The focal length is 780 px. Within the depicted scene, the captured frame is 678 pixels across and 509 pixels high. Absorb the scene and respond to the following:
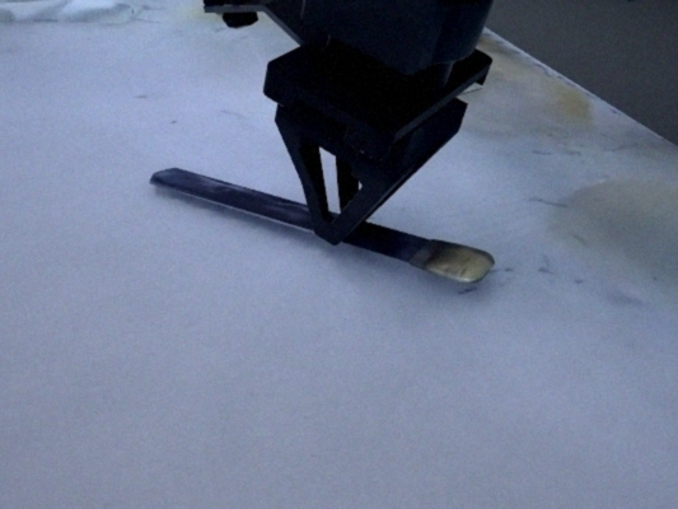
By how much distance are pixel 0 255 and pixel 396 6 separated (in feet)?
0.850

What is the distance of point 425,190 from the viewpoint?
48.0cm

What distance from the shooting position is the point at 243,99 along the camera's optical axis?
1.978 feet

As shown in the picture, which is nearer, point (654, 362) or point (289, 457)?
point (289, 457)

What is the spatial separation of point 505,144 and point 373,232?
0.165m

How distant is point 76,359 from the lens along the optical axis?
35.1cm

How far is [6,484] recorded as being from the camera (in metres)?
0.292

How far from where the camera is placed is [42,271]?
0.409 meters

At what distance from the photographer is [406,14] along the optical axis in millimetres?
294

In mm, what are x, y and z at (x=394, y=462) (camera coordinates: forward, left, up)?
(300, -21, -80)

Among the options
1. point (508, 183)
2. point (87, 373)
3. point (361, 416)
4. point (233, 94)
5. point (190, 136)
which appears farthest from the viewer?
point (233, 94)

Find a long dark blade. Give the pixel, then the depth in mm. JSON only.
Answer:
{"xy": [416, 253], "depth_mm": 394}

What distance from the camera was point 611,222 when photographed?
1.469 feet

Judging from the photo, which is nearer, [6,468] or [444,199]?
[6,468]

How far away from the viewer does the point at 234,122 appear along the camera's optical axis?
22.32 inches

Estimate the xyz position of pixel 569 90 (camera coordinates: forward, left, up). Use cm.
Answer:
(61.3, -17.9, 12.7)

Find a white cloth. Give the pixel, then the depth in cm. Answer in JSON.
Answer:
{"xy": [4, 14], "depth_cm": 77.1}

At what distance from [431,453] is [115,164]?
309 millimetres

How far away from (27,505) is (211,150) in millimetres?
295
